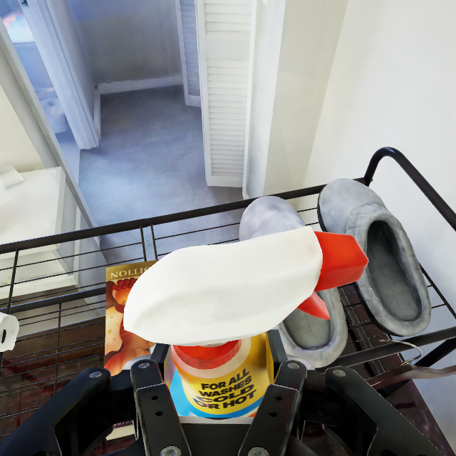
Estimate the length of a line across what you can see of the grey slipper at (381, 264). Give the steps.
Real span ≈ 24.6 cm
Edge pixels: (336, 179), (418, 333)
Apparent span = sqrt((418 - 336)^2 + (333 - 179)^2) = 174 px
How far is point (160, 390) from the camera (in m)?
0.128
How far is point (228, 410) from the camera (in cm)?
19.6
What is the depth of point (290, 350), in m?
0.395
